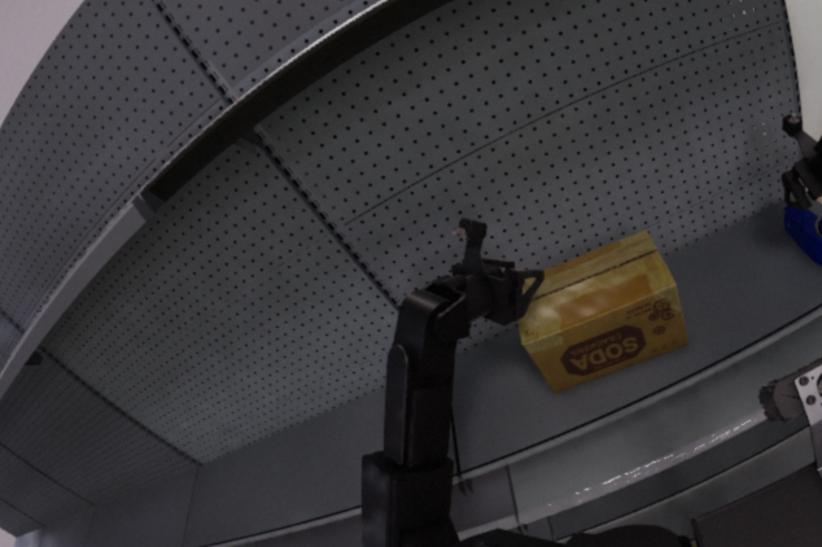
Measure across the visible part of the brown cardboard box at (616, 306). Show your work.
Actual span: about 25.5 cm
Edges: (521, 344), (675, 283)
Span in pixels = sqrt((675 - 521)^2 + (344 - 283)^2) = 166 px
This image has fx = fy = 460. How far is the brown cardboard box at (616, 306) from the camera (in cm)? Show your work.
Depth = focal length * actual span / span in pixels = 460 * 25.5 / 166 = 70.7 cm
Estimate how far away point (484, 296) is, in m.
0.585
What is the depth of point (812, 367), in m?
0.268
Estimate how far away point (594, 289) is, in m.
0.707
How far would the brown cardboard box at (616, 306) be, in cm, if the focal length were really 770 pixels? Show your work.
Depth = focal length * actual span / span in pixels = 770 * 25.5 / 166 = 118.3 cm
